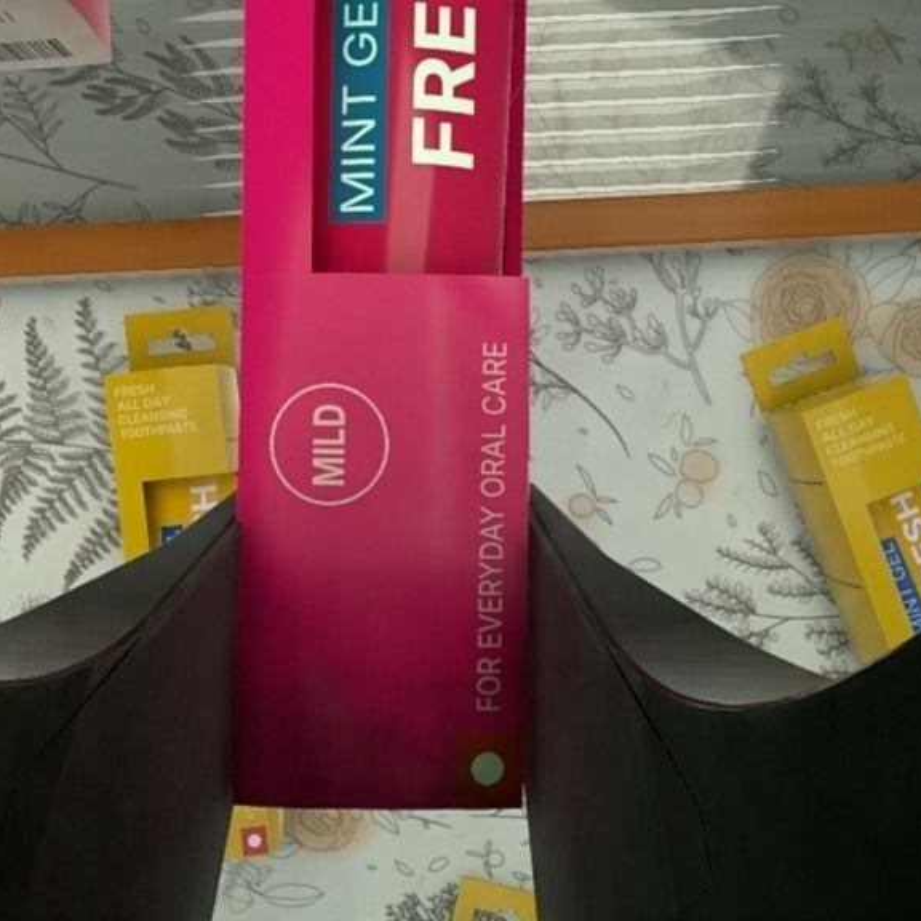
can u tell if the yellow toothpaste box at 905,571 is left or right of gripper Right
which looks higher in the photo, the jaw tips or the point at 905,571 The jaw tips
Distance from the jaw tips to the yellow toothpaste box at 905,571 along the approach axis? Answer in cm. 7.8 cm
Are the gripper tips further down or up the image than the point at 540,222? Down
